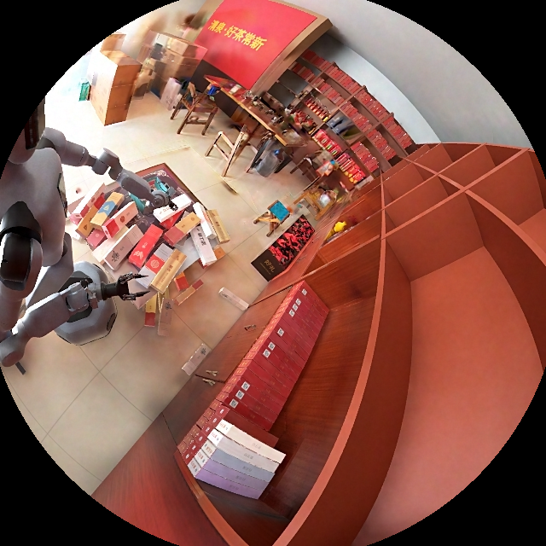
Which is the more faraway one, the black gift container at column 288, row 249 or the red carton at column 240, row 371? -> the black gift container
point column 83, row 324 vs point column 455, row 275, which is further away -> point column 83, row 324
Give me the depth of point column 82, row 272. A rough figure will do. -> approx. 86 centimeters
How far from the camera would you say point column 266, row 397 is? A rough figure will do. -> approx. 80 centimeters
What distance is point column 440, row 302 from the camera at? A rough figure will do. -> approx. 64 centimeters
